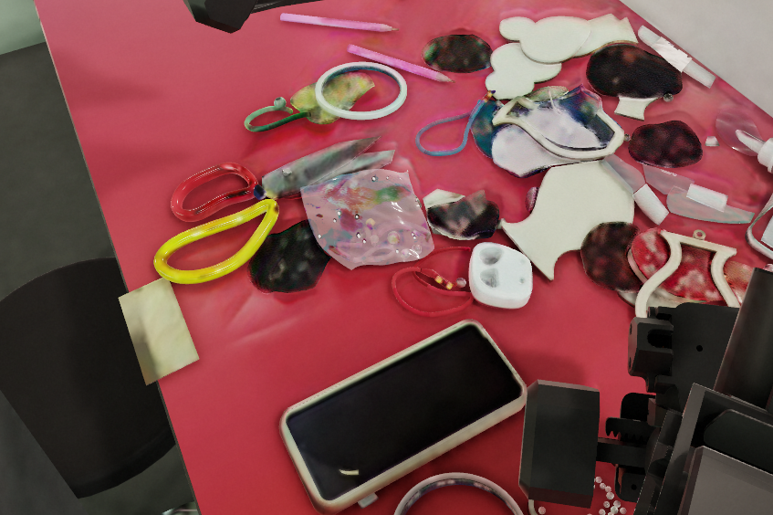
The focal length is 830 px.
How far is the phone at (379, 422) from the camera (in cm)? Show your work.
True span ≈ 16.5 cm
Opposite edges: (296, 469), (503, 354)
Span in pixels = √((503 − 296)² + (469 − 354)²) = 237 px
Distance from the camera = focal length × true span / span in pixels = 830 × 16.5 / 237 = 57.8 cm
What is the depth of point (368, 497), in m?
0.534
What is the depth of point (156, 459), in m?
0.880
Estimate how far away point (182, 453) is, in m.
0.564
